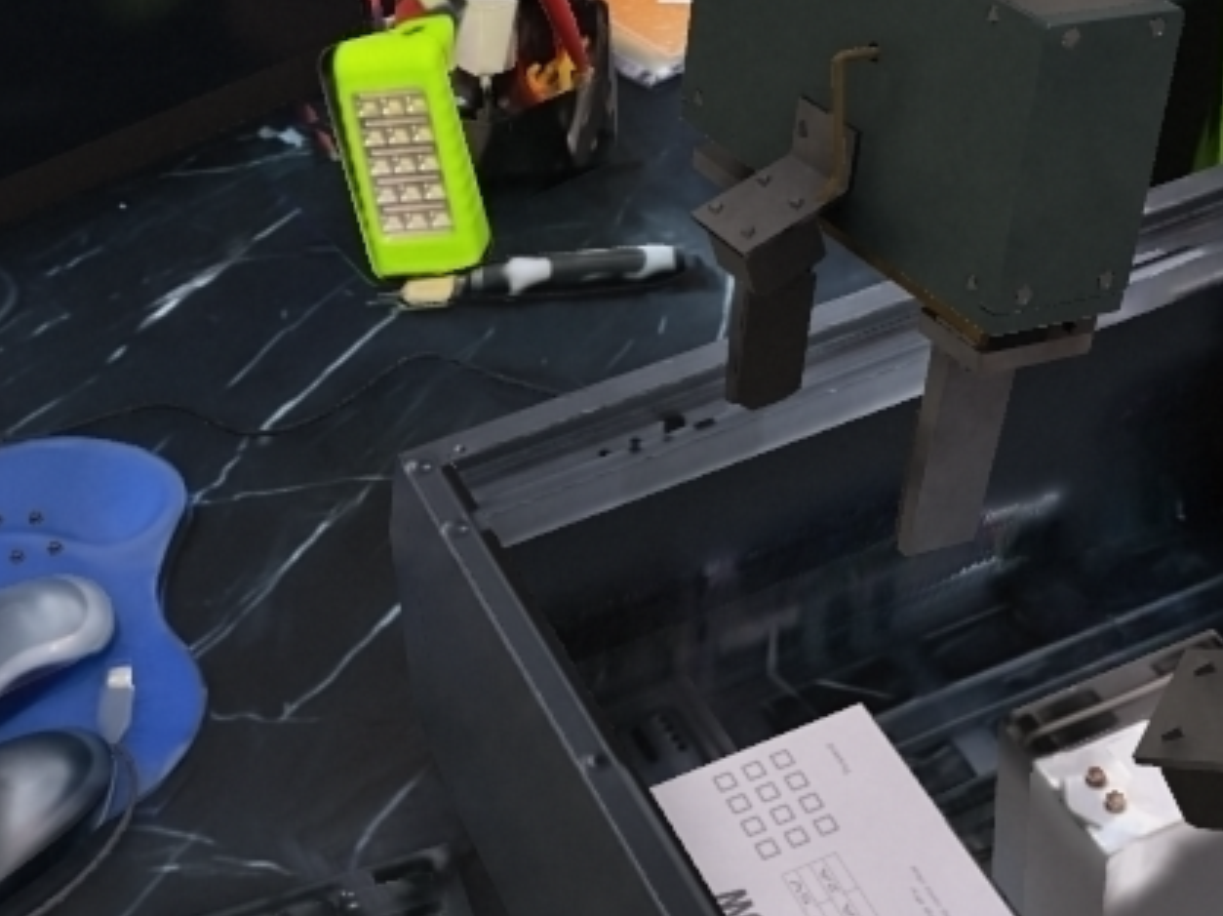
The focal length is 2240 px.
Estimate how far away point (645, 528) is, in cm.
83.9
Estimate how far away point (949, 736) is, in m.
0.879
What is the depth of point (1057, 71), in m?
0.531
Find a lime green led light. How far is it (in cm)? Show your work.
Location: (399, 212)
Opposite edges: (345, 170), (464, 138)
Apparent size = √((464 - 345)² + (170 - 138)²) = 123 px
True size ≈ 6.4 cm
Depth = focal length · true size / apparent size = 2240 · 6.4 / 123 = 116.6 cm
